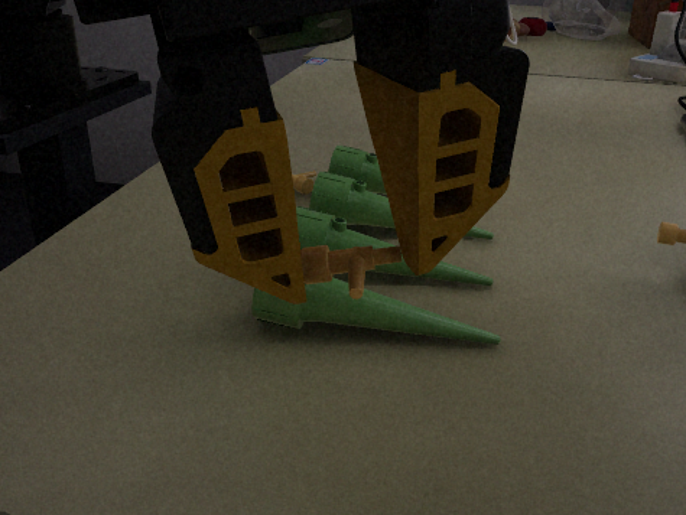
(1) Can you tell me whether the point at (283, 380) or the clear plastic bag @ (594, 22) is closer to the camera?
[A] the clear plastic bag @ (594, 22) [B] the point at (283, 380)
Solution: [B] the point at (283, 380)
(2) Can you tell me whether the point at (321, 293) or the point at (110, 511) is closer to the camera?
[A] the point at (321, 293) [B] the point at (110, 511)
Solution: [B] the point at (110, 511)
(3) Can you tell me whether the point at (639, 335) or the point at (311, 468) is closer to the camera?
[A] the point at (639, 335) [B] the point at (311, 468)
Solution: [B] the point at (311, 468)
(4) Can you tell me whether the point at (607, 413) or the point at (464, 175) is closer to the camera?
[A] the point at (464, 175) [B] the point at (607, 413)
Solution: [A] the point at (464, 175)
